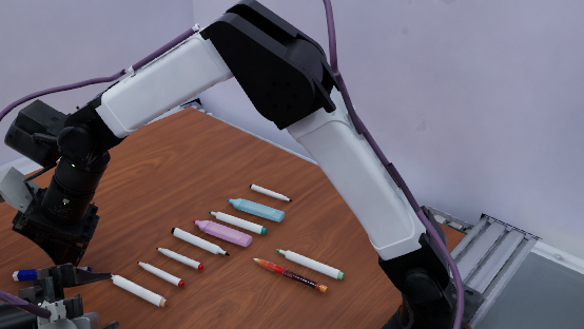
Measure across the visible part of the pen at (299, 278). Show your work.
True span ≈ 12.2 cm
Endpoints: (253, 258), (326, 290)
Apparent span = √((326 − 253)² + (290 − 258)²) = 80 px
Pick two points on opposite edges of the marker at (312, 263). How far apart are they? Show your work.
True span ≈ 11.3 cm
Endpoints: (276, 249), (343, 276)
Apparent span = √((343 − 276)² + (276 − 249)²) = 72 px
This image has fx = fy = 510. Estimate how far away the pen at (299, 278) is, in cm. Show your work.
Distance = focal length × true span / apparent span = 510 × 12.2 / 80 = 77.8 cm
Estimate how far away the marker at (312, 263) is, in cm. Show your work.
Distance = focal length × true span / apparent span = 510 × 11.3 / 72 = 80.0 cm
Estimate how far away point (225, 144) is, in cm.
109.0
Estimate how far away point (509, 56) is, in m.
0.75
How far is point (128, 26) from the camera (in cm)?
110.7
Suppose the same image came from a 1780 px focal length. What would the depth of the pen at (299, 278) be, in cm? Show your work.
Distance = focal length × true span / apparent span = 1780 × 12.2 / 80 = 271.4 cm
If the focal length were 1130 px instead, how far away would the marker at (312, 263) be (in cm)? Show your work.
Distance = focal length × true span / apparent span = 1130 × 11.3 / 72 = 177.3 cm
